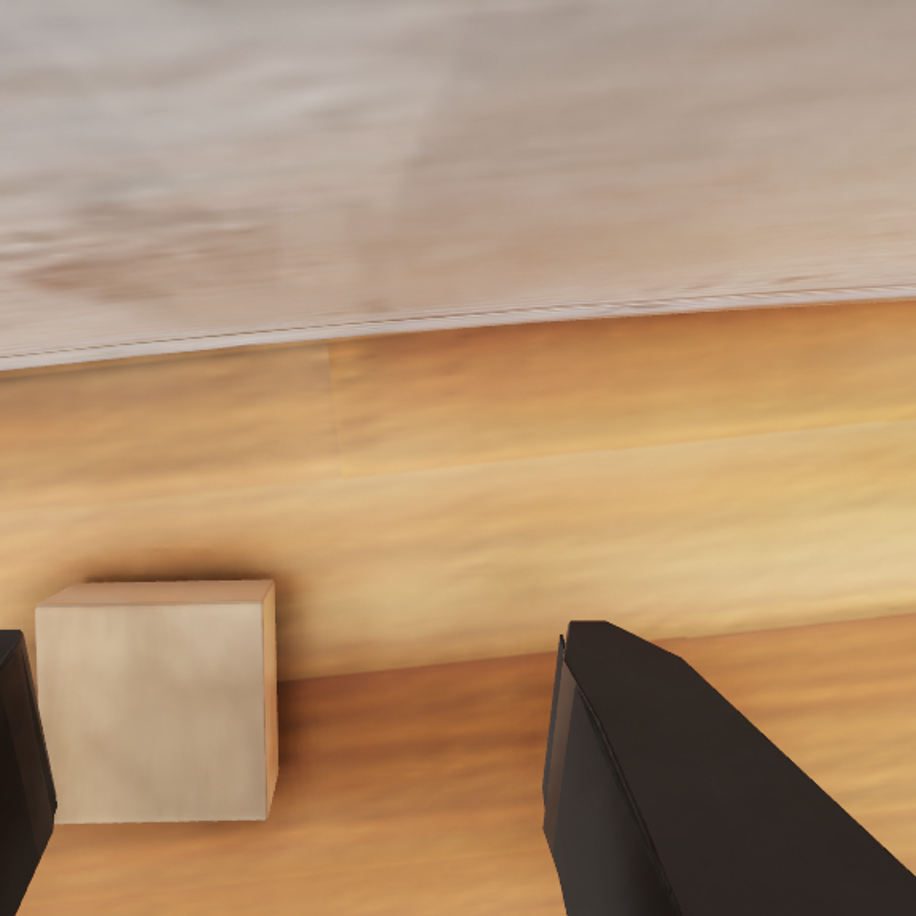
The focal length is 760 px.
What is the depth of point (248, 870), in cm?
11.5
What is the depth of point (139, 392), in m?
0.111
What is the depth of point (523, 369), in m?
0.111
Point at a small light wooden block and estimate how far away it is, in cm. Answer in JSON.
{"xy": [156, 687], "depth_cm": 9.8}
